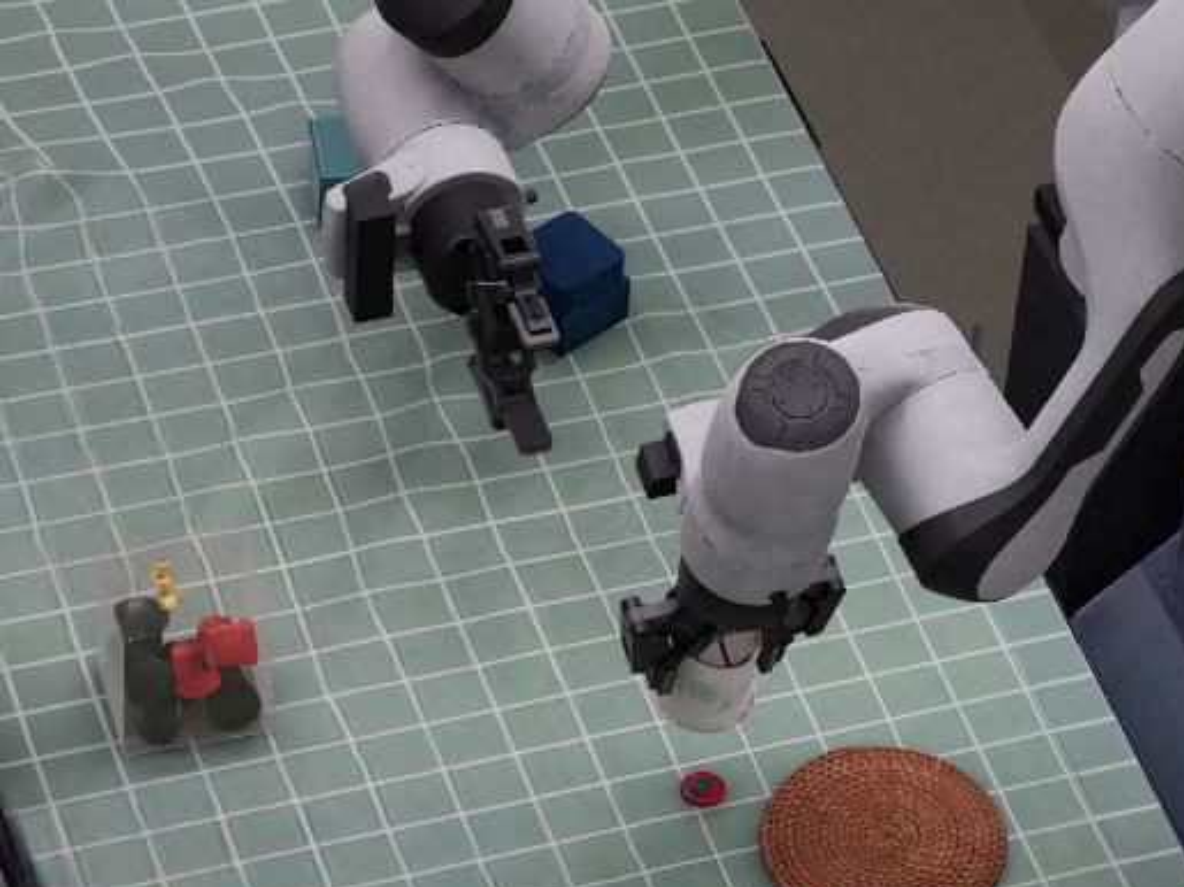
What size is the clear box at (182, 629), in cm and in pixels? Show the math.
Real span ≈ 13.4 cm
Opposite edges: (168, 533), (199, 741)
Span in the image = √((199 - 168)² + (741 - 533)²) = 210 px
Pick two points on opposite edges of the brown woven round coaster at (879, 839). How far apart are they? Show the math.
Real span ≈ 15.5 cm
Opposite edges: (758, 841), (1006, 841)
Span in the image = 1006 - 758 = 248 px
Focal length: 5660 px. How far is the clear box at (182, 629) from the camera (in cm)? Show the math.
Depth = focal length × real span / span in the image = 5660 × 13.4 / 210 = 361.2 cm
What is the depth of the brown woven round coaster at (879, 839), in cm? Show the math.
Depth = focal length × real span / span in the image = 5660 × 15.5 / 248 = 353.8 cm
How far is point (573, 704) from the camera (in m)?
3.602
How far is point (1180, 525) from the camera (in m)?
4.008
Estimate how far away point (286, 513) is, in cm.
370.0
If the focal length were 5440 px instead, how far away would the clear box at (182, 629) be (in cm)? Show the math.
Depth = focal length × real span / span in the image = 5440 × 13.4 / 210 = 347.1 cm
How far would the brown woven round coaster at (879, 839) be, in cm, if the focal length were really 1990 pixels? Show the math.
Depth = focal length × real span / span in the image = 1990 × 15.5 / 248 = 124.4 cm
